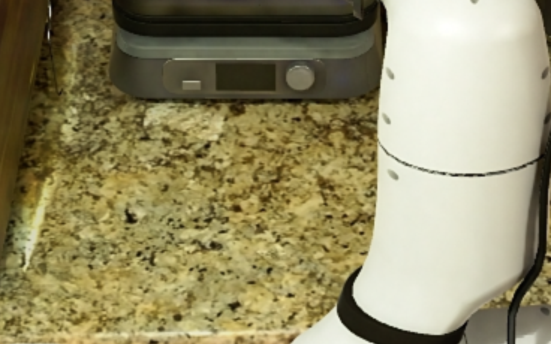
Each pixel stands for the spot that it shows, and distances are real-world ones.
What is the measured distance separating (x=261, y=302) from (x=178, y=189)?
177 millimetres

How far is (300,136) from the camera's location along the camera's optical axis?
1.886 m

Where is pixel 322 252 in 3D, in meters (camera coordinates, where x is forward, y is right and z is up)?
(1.770, 0.047, -0.080)

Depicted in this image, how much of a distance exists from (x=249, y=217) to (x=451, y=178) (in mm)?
743

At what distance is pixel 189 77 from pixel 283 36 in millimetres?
110

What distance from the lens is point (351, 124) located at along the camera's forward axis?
6.230 feet

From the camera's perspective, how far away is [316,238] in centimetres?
178.3

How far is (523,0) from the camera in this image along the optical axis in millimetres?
1062

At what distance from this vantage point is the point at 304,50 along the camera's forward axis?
187.4 centimetres

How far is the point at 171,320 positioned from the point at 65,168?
24.0cm

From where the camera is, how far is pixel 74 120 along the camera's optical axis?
1.905 metres

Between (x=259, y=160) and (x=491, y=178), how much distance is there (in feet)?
2.629

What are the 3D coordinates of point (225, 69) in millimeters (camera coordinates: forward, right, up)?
(1882, -54, 110)

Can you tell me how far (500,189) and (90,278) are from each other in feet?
2.448

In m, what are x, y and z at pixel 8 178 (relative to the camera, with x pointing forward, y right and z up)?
(1.795, -0.272, -0.007)

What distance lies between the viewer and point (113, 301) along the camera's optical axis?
1.725 metres

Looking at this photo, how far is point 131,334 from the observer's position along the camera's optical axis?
169.6cm

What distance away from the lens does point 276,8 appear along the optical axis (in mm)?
1859
